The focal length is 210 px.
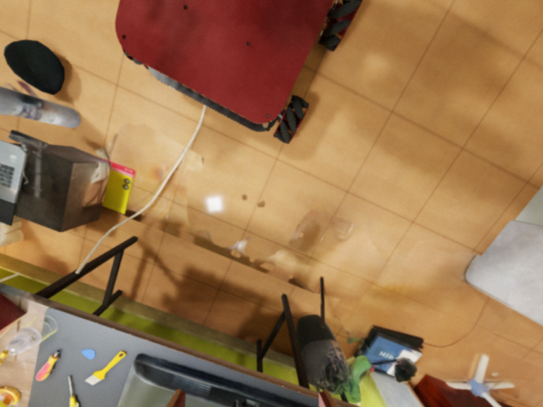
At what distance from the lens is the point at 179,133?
1.02 m

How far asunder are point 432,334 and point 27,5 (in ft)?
8.56

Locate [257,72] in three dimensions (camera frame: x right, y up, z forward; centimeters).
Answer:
(-5.2, 38.2, 70.4)

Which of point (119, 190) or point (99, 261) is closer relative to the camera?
point (99, 261)

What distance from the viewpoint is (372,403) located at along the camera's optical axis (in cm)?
108.5

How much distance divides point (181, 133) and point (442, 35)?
1188 mm

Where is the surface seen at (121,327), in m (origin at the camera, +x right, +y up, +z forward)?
(-0.338, -0.282, 0.410)

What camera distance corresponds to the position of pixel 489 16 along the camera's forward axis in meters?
1.07

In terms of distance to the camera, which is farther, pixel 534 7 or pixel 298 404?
pixel 534 7

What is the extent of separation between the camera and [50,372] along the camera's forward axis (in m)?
0.40

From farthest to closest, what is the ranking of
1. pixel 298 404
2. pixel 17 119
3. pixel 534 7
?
pixel 534 7, pixel 17 119, pixel 298 404

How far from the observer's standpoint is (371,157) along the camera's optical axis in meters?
1.11

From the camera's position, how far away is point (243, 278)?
1161 millimetres

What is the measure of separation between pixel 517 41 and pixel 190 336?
206.3cm

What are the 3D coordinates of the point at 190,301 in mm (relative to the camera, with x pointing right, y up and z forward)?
(-491, -602, 1158)

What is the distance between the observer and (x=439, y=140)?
3.705ft

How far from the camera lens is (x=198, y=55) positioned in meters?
0.68

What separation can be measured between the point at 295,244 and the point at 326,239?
172 millimetres

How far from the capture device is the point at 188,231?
43.11 inches

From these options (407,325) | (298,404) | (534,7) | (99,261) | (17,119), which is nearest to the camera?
(298,404)

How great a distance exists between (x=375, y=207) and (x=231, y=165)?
765 millimetres

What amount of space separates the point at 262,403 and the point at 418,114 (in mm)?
1278

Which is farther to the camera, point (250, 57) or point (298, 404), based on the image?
point (250, 57)
